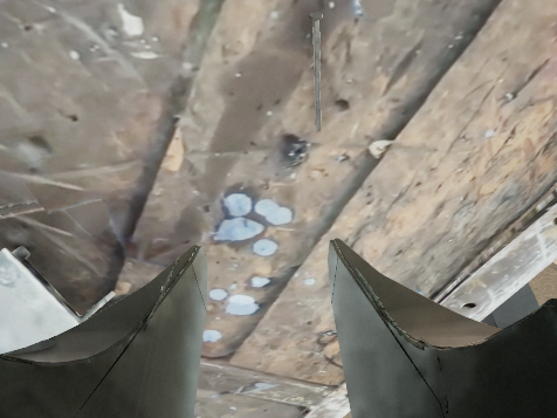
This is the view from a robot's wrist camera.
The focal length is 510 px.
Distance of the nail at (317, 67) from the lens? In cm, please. Estimated at 16.5 cm.
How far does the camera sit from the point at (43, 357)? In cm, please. 6.8 cm from the camera.
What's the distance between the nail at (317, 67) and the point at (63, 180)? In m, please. I'd say 0.108 m.
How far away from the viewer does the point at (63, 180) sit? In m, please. Approximately 0.199 m.
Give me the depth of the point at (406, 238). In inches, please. I'd say 8.9 in.
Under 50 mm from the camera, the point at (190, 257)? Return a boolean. false
